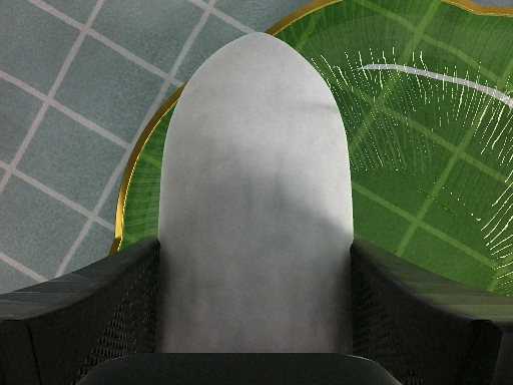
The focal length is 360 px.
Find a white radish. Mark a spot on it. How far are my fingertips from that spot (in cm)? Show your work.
Where the fingertips would meet: pixel (253, 259), depth ≈ 11.4 cm
White radish: pixel (237, 276), depth ≈ 8.1 cm
Forward = object depth − fingertip depth = 8.1 − 11.4 = -3.3 cm
Right of the fingertips ≈ -0.3 cm
Down from the fingertips ≈ -0.2 cm
Distance = √(forward² + right² + down²) = √((-3.3)² + (-0.3)² + (-0.2)²) = 3.3 cm
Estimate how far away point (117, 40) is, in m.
0.18
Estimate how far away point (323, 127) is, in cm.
8.7
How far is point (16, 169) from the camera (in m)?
0.18
